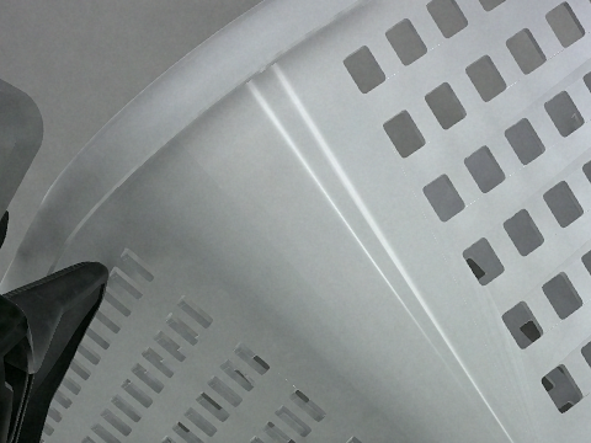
Compute the depth of pixel <186, 415> in camera coordinates. [millimeters] Answer: 548
What distance separates pixel <140, 307> from the camera (millimeters)? Answer: 522
What distance is pixel <328, 270> from the camera at (millimeters)? Answer: 486
Work out how far pixel <434, 230> is from the camera's viewpoint. [millimeters] Answer: 491
